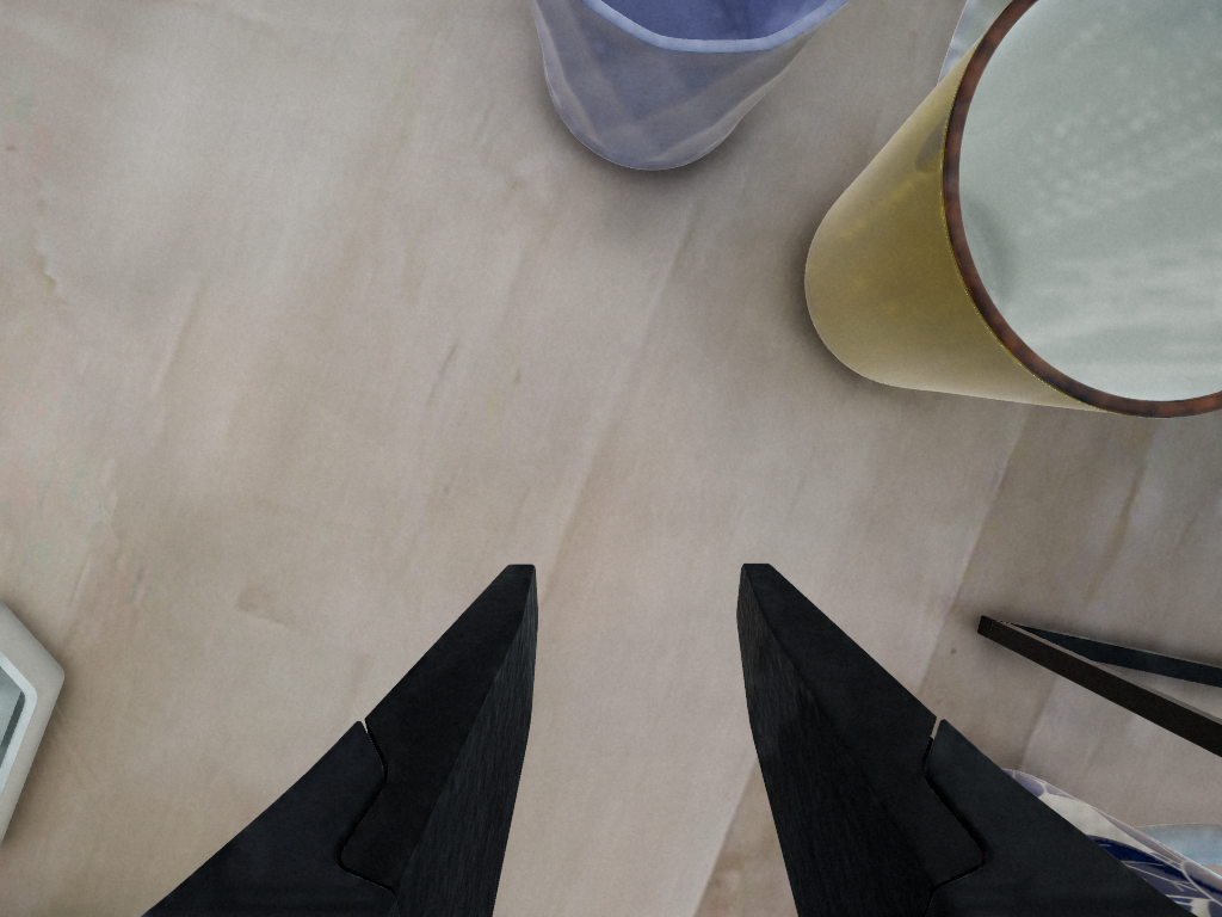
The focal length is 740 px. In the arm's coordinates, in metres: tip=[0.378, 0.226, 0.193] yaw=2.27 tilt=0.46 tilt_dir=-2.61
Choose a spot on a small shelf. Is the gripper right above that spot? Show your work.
Small shelf: at (1051, 646)
Spot straight below the gripper: (586, 487)
Error right in the image ≈ 0.145 m
Error up in the image ≈ -0.049 m
Image right, in the arm's axes = (cos(yaw), sin(yaw)) = (cos(2.27), sin(2.27)) = (-0.644, 0.765)
Image up, in the arm's axes = (-sin(yaw), cos(yaw)) = (-0.765, -0.644)
Move = error right × image right + error up × image up = 0.145 × (-0.644, 0.765) + (-0.049) × (-0.765, -0.644) = (-0.056, 0.142) m
New position = tip + move = (0.378, 0.226) + (-0.056, 0.142) = (0.322, 0.368) m
Length of the move = √((-0.056)² + 0.142²) = 0.153 m
Lined up (within 0.02 m)? 0.153 ≥ 0.02, so no
